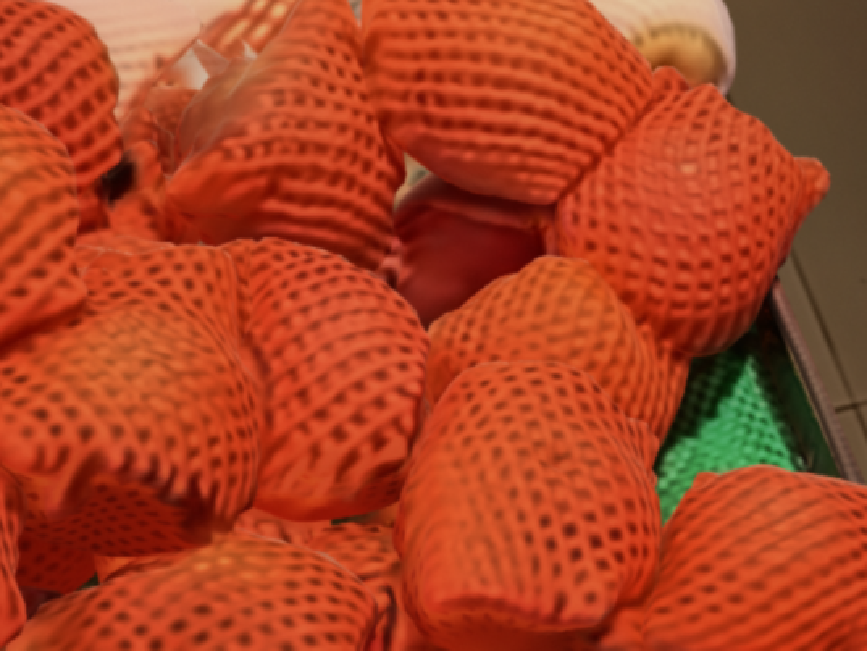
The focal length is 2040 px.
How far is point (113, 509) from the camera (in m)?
0.65
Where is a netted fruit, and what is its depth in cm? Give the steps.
Pixel: (105, 443)
Edges: (67, 324), (193, 549)
Size in pixels = √((193 - 67)² + (549 - 324)²) = 258 px
Actual size ≈ 8.3 cm
Depth = focal length · actual size / size in pixels = 2040 · 8.3 / 258 = 65.6 cm
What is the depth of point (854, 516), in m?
0.70
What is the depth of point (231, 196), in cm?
74.4
